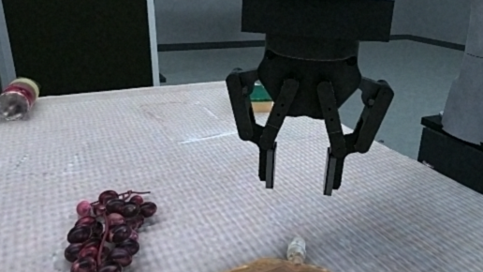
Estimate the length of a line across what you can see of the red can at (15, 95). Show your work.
Actual span: about 5.7 cm
Opposite edges: (7, 87), (29, 110)
Apparent span = sqrt((29 - 7)^2 + (110 - 87)^2) = 32 px
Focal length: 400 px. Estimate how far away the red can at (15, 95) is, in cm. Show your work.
Depth = focal length * actual span / apparent span = 400 * 5.7 / 32 = 71.2 cm
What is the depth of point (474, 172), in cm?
66.1
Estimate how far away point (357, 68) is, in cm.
31.5
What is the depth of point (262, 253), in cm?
38.9
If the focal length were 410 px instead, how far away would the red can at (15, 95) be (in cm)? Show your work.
Depth = focal length * actual span / apparent span = 410 * 5.7 / 32 = 73.0 cm
